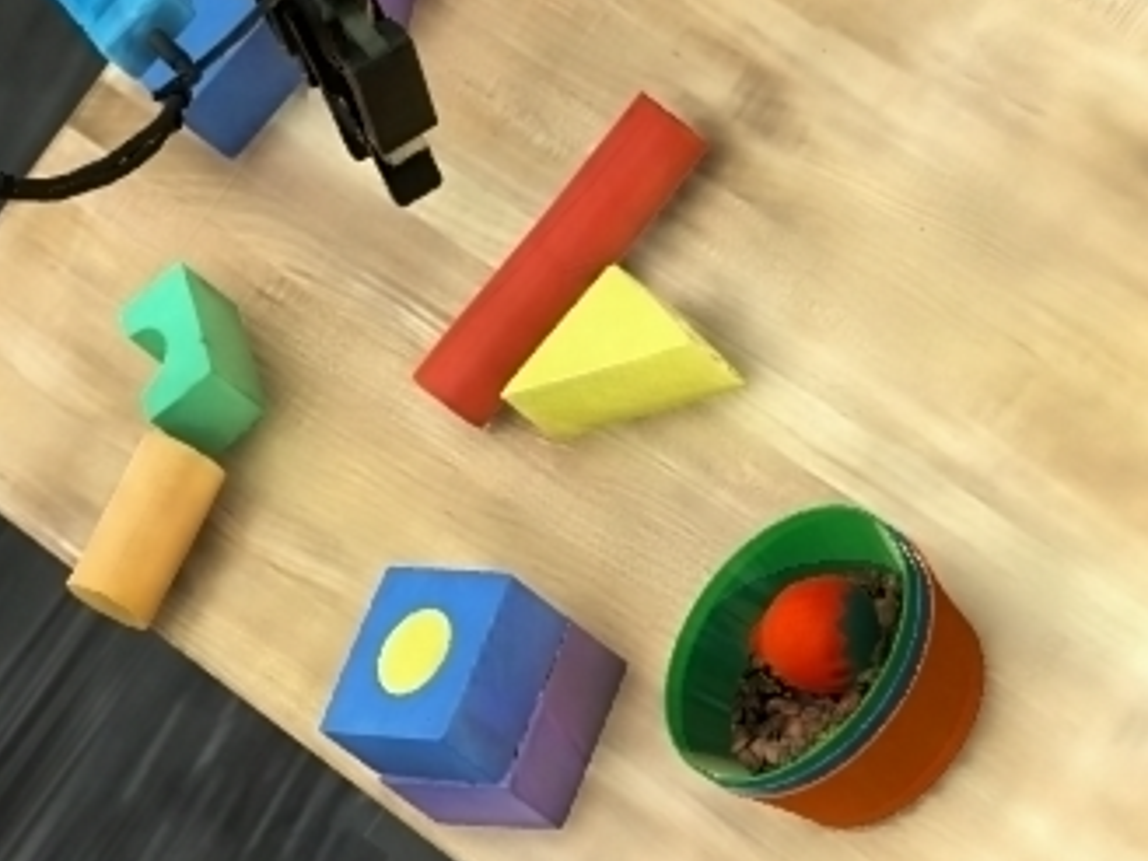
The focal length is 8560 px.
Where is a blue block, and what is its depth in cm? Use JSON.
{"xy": [362, 715], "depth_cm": 342.8}
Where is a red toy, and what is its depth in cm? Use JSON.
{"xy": [824, 624], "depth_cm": 328.5}
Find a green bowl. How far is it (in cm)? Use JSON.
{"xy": [705, 743], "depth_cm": 331.9}
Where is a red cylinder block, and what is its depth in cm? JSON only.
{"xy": [596, 190], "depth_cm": 356.1}
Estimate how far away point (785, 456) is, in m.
3.450
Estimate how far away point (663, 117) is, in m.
3.558
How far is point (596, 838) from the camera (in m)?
3.413
